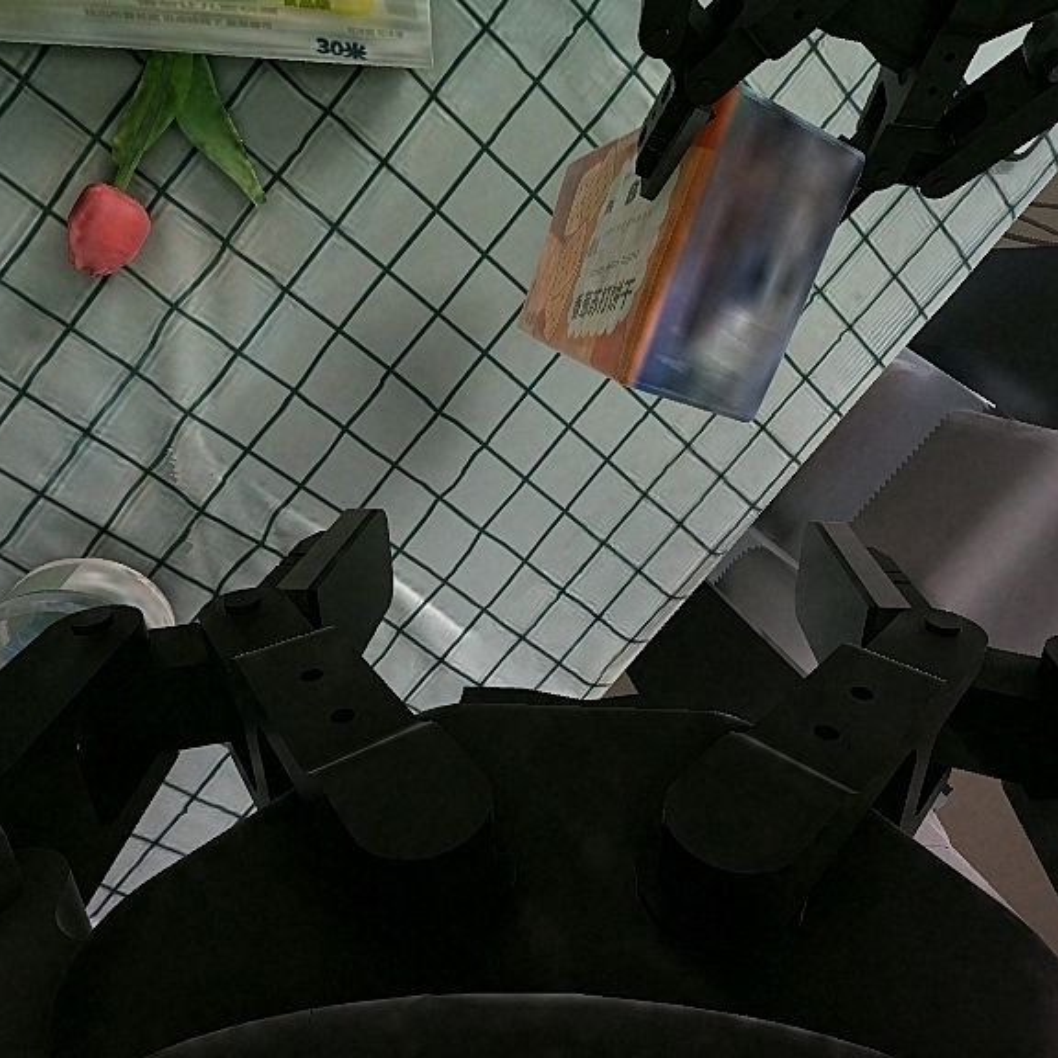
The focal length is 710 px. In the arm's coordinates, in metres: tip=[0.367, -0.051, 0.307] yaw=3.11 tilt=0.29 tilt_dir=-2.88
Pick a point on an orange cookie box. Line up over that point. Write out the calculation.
Orange cookie box: pixel (629, 300)
Where the gripper would land: (462, 366)
Offset right in the picture ~ 0.036 m
Offset up in the picture ~ 0.048 m
Picture right, in the arm's axes = (cos(yaw), sin(yaw)) = (cos(3.11), sin(3.11)) = (-1.000, 0.032)
Picture up, in the arm's axes = (-sin(yaw), cos(yaw)) = (-0.032, -1.000)
Move = offset right * picture right + offset up * picture up = 0.036 * (-1.000, 0.032) + 0.048 * (-0.032, -1.000) = (-0.038, -0.047) m
New position = tip + move = (0.367, -0.051) + (-0.038, -0.047) = (0.329, -0.098) m
Length of the move = sqrt((-0.038)**2 + (-0.047)**2) = 0.060 m
Lined up before the move (within 0.02 m)? 0.060 >= 0.02, so no
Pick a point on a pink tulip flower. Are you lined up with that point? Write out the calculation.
Pink tulip flower: pixel (118, 228)
Where the gripper would land: (462, 366)
Offset right in the picture ~ -0.177 m
Offset up in the picture ~ 0.073 m
Picture right, in the arm's axes = (cos(yaw), sin(yaw)) = (cos(3.11), sin(3.11)) = (-1.000, 0.032)
Picture up, in the arm's axes = (-sin(yaw), cos(yaw)) = (-0.032, -1.000)
Move = offset right * picture right + offset up * picture up = -0.177 * (-1.000, 0.032) + 0.073 * (-0.032, -1.000) = (0.175, -0.079) m
New position = tip + move = (0.367, -0.051) + (0.175, -0.079) = (0.542, -0.130) m
Length of the move = sqrt(0.175**2 + (-0.079)**2) = 0.192 m
Lined up (within 0.02 m)? 0.192 >= 0.02, so no
